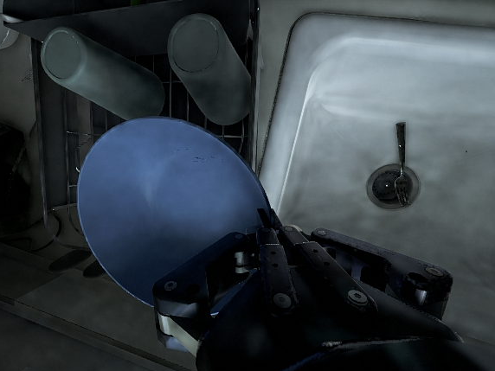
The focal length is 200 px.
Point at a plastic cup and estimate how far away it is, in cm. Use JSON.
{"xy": [79, 59], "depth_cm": 20.2}
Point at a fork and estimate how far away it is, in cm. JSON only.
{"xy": [400, 126], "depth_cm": 46.5}
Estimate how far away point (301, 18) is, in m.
0.312
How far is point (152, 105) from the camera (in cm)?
30.2
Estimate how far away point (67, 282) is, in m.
0.439
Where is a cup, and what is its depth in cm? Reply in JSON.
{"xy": [205, 47], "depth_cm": 17.7}
